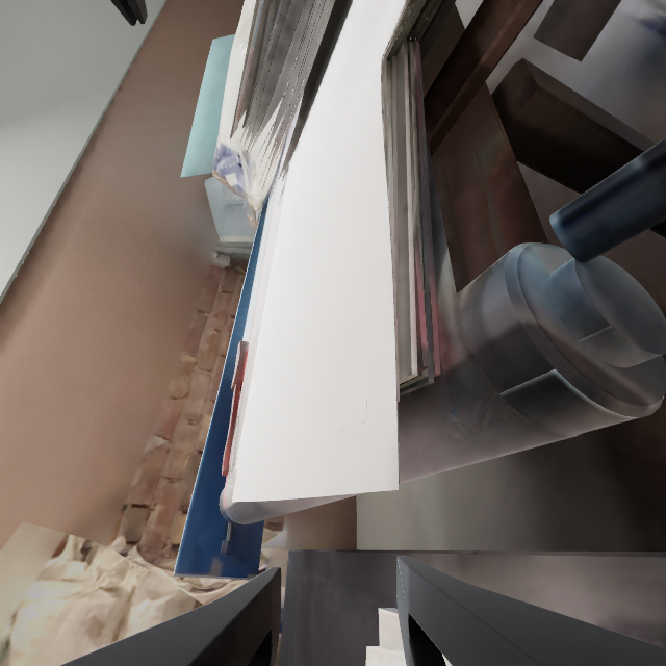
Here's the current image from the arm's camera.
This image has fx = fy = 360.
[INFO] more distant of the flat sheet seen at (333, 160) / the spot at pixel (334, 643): The spot at pixel (334, 643)
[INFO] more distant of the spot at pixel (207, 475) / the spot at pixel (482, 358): The spot at pixel (207, 475)
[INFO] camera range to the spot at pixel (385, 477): 5.0 inches
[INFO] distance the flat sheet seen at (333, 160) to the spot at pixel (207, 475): 26.1 inches
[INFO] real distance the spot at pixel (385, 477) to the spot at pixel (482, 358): 2.3 inches
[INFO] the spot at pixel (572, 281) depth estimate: 5.0 inches
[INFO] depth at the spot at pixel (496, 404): 5.5 inches
